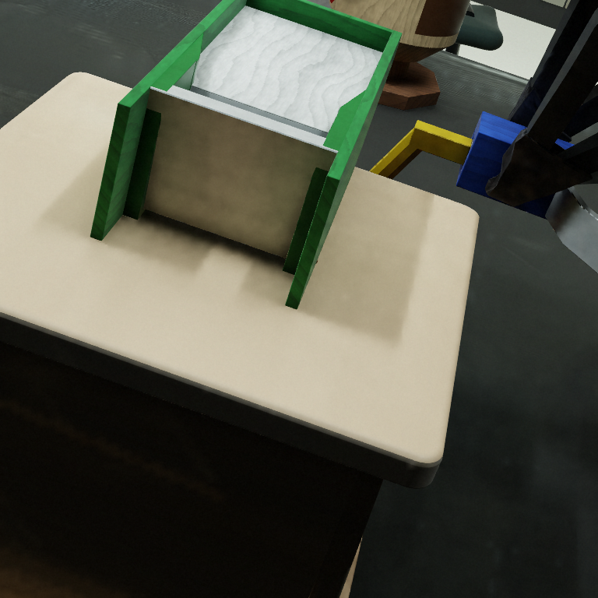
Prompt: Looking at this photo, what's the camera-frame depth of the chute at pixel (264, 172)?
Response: 307 millimeters

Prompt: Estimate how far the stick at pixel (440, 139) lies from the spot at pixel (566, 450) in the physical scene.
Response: 149 millimeters

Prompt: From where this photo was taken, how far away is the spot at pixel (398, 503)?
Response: 423 millimeters

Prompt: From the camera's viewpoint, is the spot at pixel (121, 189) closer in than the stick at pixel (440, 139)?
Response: yes

